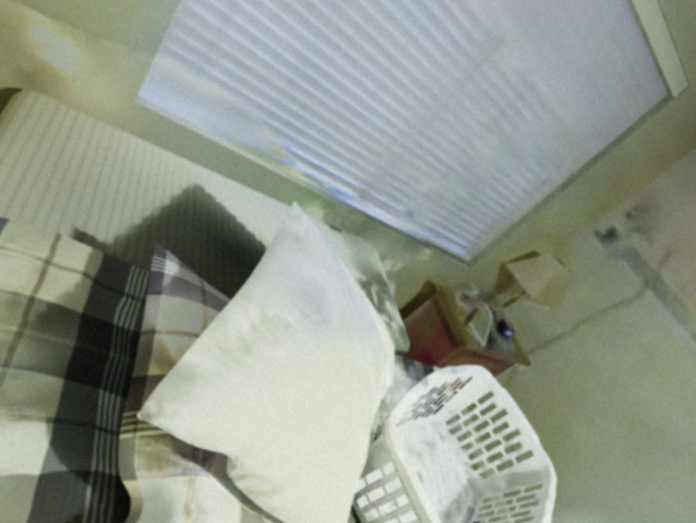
direct distance the white laundry basket at <414, 522>–the spot at <263, 359>: 0.47 m
the spot at <117, 185> camera distance: 1.15 m
camera range to the white laundry basket at <414, 522>: 0.76 m
the cream pillow at <311, 414> or the spot at <6, 164> in front: the cream pillow at <311, 414>
the spot at <249, 326> camera distance: 0.65 m
camera range to the spot at <286, 329>: 0.68 m
estimated 3D distance, the cream pillow at <311, 414> to the spot at <117, 185>: 0.87 m
the spot at <34, 176> vs the spot at <357, 354> nearer: the spot at <357, 354>
